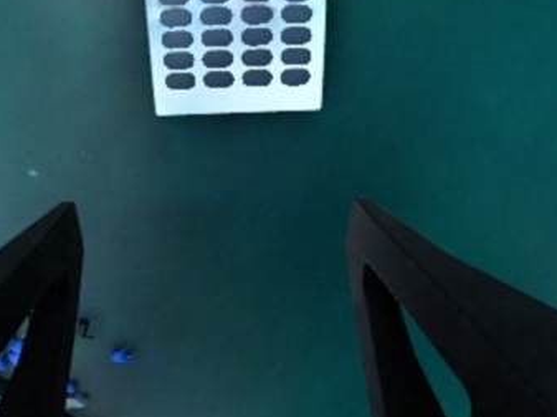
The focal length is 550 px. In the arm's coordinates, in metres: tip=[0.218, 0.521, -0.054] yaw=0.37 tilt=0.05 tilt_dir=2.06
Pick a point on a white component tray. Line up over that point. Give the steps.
White component tray: at (200, 52)
Where the gripper would land: (213, 121)
Gap right in the image ~ -0.003 m
Gap up in the image ~ 0.024 m
Image right, in the arm's axes = (cos(yaw), sin(yaw)) = (cos(0.37), sin(0.37)) = (0.932, 0.362)
Image up, in the arm's axes = (-sin(yaw), cos(yaw)) = (-0.362, 0.932)
Move = gap right * image right + gap up * image up = -0.003 * (0.932, 0.362) + 0.024 * (-0.362, 0.932) = (-0.011, 0.021) m
Target = tip + move = (0.218, 0.521) + (-0.011, 0.021) = (0.207, 0.542) m
Distance to move = sqrt((-0.011)**2 + 0.021**2) = 0.024 m
Lined up before moving (within 0.02 m)? 0.024 >= 0.02, so no
